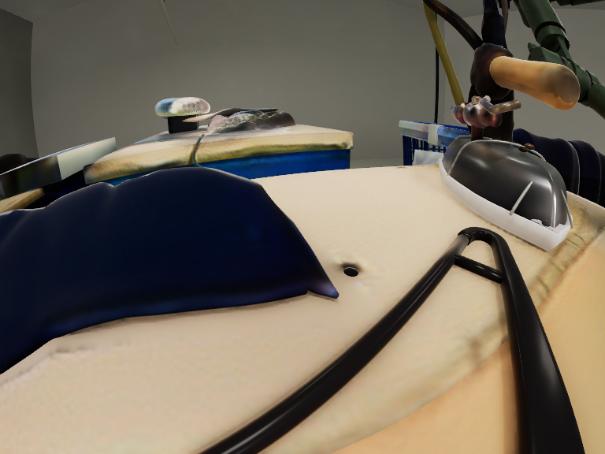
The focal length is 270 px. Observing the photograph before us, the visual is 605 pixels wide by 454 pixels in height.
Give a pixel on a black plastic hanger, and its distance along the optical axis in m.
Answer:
(540, 385), 0.048 m

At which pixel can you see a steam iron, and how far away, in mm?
(476,180), 188 mm

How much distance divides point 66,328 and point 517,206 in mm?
266

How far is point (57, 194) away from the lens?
63.6cm

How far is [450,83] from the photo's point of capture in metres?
0.240

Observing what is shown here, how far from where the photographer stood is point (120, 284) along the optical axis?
0.100 m

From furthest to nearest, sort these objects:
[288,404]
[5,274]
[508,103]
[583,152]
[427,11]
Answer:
[583,152]
[427,11]
[508,103]
[5,274]
[288,404]

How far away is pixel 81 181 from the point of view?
80.3 centimetres

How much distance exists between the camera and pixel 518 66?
0.137 metres

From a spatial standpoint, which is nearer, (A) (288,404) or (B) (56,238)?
(A) (288,404)

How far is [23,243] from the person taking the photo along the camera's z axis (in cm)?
10.8

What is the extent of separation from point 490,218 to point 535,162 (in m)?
0.061

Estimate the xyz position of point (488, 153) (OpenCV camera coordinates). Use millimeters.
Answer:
(159, -63, 186)

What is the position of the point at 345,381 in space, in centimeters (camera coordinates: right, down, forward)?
(1.2, 4.3, 6.6)

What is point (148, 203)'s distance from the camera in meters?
0.140

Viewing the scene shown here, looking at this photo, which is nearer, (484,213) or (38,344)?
(38,344)

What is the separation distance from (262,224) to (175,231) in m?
0.048

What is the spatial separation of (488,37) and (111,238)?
1.247 ft

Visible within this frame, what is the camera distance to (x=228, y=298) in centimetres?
9.9
